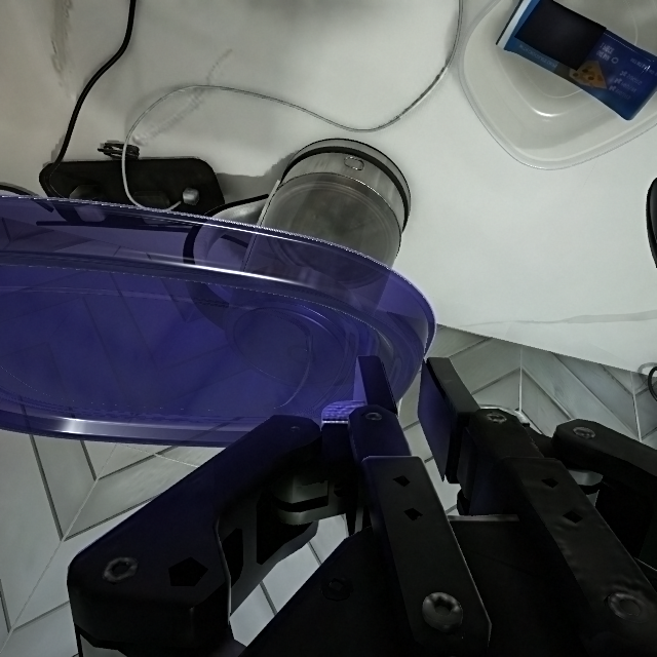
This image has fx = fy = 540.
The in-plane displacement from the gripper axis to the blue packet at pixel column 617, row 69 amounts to 224 millimeters to the right and 119 millimeters up.
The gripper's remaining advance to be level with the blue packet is 322 millimeters.
